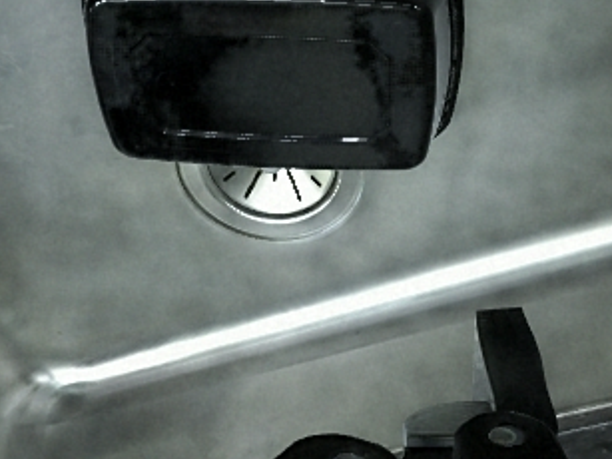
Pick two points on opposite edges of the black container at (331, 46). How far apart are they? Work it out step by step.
Physical span ~ 20.3 cm
Edge pixels: (88, 47), (463, 47)
Span in pixels = 463 - 88 = 375 px
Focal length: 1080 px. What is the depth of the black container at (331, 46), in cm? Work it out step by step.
Distance = focal length * physical span / span in pixels = 1080 * 20.3 / 375 = 58.5 cm
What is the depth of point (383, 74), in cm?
57.0
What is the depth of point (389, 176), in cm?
67.5
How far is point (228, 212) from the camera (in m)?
0.707
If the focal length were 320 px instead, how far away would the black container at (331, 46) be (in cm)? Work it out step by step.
Distance = focal length * physical span / span in pixels = 320 * 20.3 / 375 = 17.3 cm
